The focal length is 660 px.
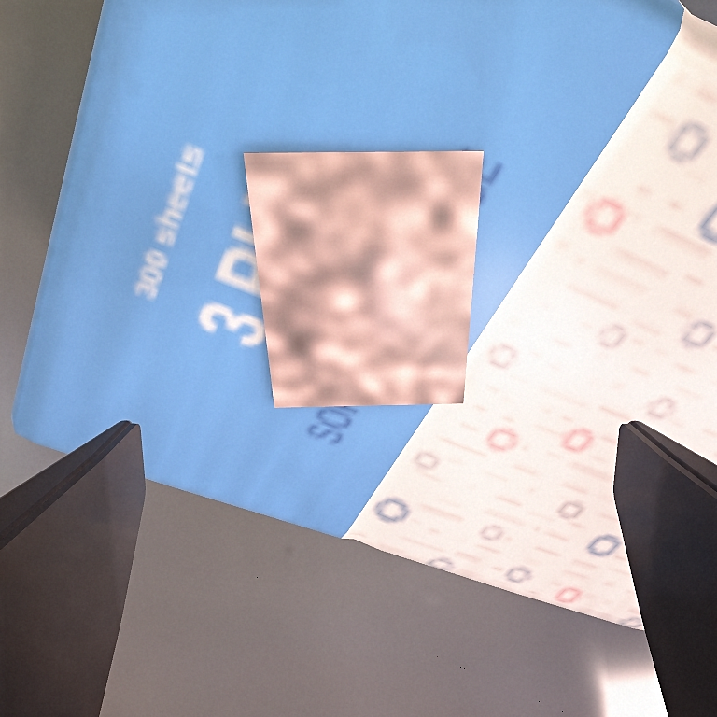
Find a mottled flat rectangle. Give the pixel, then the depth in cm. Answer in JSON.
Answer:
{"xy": [343, 293], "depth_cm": 13.9}

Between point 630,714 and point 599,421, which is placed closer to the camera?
point 599,421

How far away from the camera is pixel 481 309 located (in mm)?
146

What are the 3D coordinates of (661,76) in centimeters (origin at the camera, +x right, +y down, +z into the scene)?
(5.6, -5.2, 12.0)

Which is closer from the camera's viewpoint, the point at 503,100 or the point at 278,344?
the point at 503,100

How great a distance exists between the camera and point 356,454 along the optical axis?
0.170 metres

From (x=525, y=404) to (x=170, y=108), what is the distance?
0.103 m

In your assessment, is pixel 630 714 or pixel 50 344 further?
pixel 630 714

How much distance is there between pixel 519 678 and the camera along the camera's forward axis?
380 millimetres

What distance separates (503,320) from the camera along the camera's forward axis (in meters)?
0.149

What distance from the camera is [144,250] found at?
0.138 meters

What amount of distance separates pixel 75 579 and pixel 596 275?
0.381ft

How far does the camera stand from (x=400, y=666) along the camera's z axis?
37.2cm

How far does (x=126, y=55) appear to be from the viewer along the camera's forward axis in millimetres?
117

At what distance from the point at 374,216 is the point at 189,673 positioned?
0.336 meters

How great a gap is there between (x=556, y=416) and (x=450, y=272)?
0.051m

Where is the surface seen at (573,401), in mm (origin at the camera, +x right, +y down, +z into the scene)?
(53, 11, 161)

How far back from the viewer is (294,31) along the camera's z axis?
0.115 meters
